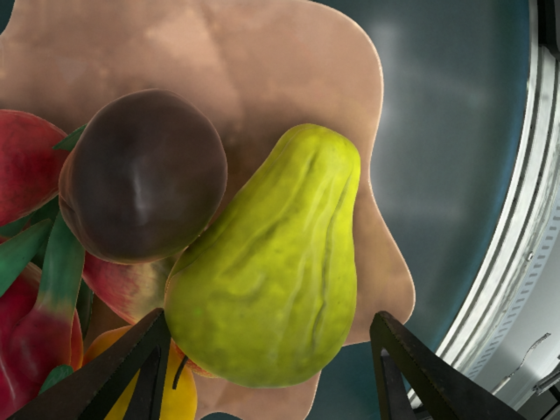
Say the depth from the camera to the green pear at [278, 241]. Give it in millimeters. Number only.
76
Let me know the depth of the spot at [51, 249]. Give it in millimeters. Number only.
81
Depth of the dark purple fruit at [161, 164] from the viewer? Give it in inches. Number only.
3
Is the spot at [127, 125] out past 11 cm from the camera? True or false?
False.
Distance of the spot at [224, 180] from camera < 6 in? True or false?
True.
